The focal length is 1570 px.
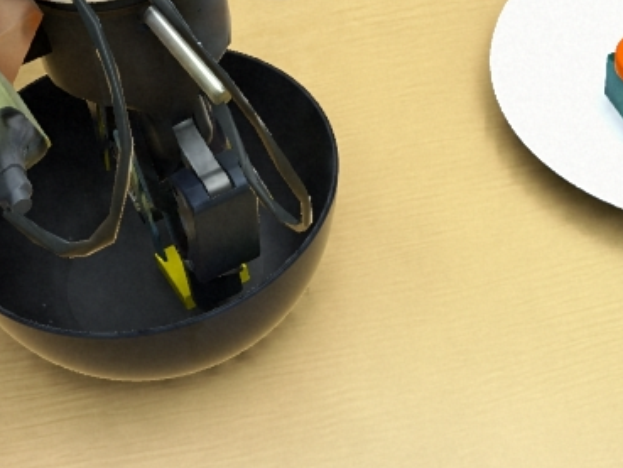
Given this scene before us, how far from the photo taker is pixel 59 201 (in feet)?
2.410

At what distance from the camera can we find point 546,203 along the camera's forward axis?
717 millimetres

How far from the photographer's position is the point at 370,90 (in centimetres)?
78.1

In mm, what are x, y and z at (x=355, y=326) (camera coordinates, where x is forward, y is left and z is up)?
(681, -19, -40)

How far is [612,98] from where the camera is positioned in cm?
74.7

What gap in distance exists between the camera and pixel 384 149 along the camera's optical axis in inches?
29.62

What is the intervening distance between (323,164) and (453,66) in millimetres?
129

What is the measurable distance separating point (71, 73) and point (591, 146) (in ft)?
0.846

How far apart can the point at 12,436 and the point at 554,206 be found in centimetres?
26.2

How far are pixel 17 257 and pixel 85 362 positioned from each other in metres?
0.101

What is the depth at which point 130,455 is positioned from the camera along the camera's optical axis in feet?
2.129

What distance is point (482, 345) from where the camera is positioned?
66.6cm

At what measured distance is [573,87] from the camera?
75.9cm

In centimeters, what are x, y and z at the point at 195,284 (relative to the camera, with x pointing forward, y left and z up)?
(66.6, 5.0, -2.2)

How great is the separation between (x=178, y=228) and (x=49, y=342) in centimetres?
6.9

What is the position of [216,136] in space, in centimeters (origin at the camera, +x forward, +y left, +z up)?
(62.8, 3.8, 3.9)

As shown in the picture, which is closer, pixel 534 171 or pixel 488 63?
pixel 534 171

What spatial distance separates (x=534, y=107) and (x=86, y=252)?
324 mm

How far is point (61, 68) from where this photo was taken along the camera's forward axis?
1.910 ft
